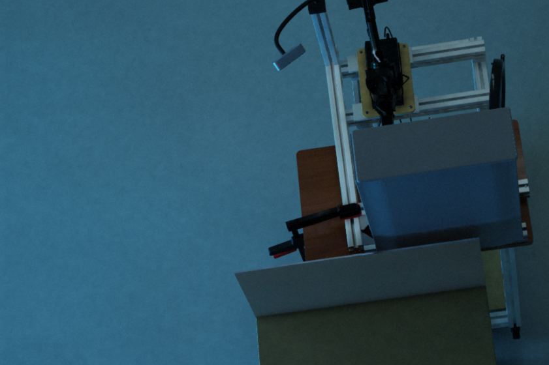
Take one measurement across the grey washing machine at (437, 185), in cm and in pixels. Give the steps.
Real span ≈ 38.3 cm
Edge pixels: (360, 197), (517, 174)
Apparent span = √((517 - 360)² + (197 - 174)²) = 159 px
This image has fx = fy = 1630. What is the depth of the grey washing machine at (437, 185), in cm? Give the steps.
Depth = focal length × real span / apparent span = 1630 × 38.3 / 159 = 392.6 cm
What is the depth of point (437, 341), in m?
4.325
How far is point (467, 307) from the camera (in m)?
4.354
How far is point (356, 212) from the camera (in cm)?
430.6
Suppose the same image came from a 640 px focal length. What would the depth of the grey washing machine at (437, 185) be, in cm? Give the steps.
Depth = focal length × real span / apparent span = 640 × 38.3 / 159 = 154.2 cm
